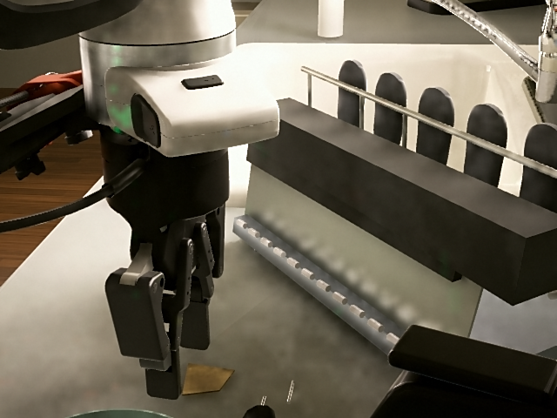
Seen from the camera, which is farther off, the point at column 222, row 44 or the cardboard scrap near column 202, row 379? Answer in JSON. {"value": "cardboard scrap near column 202, row 379"}
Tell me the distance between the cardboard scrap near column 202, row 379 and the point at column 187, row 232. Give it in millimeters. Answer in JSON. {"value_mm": 117}
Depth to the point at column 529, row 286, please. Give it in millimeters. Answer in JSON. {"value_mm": 463}
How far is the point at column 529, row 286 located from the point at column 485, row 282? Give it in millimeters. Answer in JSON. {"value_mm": 26}
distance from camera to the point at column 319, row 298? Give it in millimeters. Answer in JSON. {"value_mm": 651}
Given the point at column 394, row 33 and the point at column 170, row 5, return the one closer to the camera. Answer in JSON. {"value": "point at column 170, row 5"}
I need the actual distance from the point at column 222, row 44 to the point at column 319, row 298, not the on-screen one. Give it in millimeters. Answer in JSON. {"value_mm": 257}
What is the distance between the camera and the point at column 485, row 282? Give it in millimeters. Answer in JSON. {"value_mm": 479}
